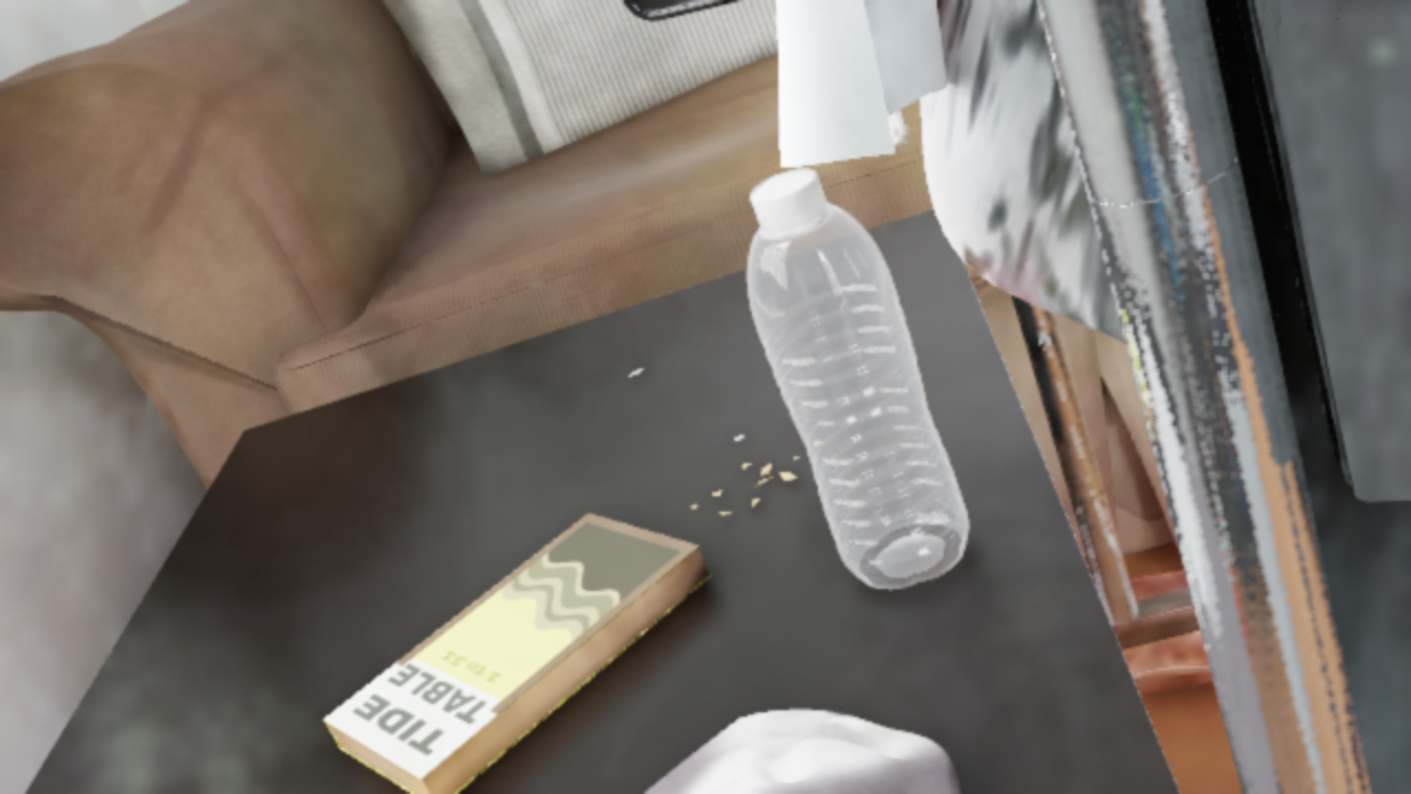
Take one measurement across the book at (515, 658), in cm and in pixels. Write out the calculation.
True span: about 18.0 cm
Edge pixels: (373, 769), (670, 538)
Apparent span = sqrt((670 - 373)^2 + (769 - 538)^2) = 376 px
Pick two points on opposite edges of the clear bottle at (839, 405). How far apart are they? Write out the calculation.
True span: about 5.8 cm
Edge pixels: (793, 421), (921, 379)
Apparent span = sqrt((921 - 793)^2 + (421 - 379)^2) = 135 px
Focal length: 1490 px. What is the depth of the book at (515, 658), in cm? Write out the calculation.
Distance = focal length * true span / apparent span = 1490 * 18.0 / 376 = 71.3 cm
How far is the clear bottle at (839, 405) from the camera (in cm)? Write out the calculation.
Distance = focal length * true span / apparent span = 1490 * 5.8 / 135 = 64.0 cm
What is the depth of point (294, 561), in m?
0.92
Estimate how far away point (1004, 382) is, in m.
0.81
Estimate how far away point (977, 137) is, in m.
0.51
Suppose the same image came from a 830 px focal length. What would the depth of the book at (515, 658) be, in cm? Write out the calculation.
Distance = focal length * true span / apparent span = 830 * 18.0 / 376 = 39.7 cm
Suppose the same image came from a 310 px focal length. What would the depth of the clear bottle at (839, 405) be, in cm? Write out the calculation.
Distance = focal length * true span / apparent span = 310 * 5.8 / 135 = 13.3 cm
